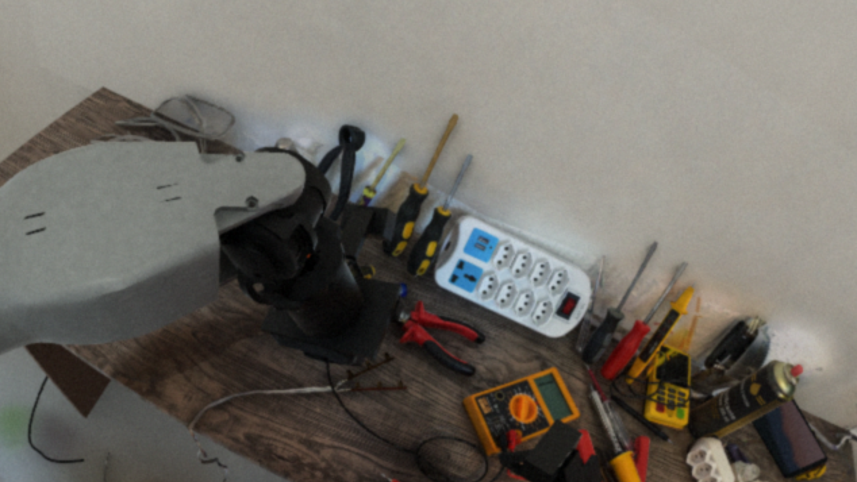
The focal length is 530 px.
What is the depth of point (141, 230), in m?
0.24
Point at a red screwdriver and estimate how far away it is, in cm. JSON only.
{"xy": [607, 371], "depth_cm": 63.8}
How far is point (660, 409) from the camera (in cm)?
62.6
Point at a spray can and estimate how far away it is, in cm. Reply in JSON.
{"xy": [718, 420], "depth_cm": 59.2}
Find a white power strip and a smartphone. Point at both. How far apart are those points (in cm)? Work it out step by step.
White power strip: pixel (477, 268), depth ≈ 64.4 cm
Smartphone: pixel (794, 440), depth ≈ 62.8 cm
Difference across the image ≈ 57.5 cm
Depth difference = 64.4 - 62.8 = 1.6 cm
Straight-line distance = sqrt(difference across the image^2 + depth difference^2) = sqrt(57.5^2 + 1.6^2) = 57.5 cm
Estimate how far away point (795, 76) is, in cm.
39.4
